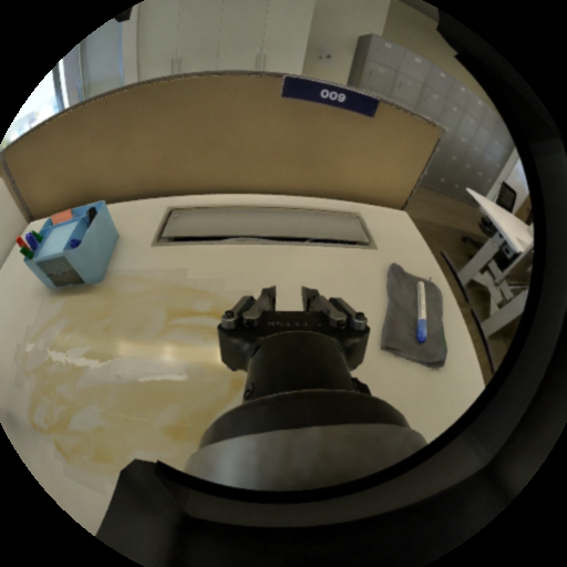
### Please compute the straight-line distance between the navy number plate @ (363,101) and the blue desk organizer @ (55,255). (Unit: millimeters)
692 millimeters

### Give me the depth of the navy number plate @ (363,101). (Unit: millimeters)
340 millimeters

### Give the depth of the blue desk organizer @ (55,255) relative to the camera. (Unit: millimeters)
234 millimeters

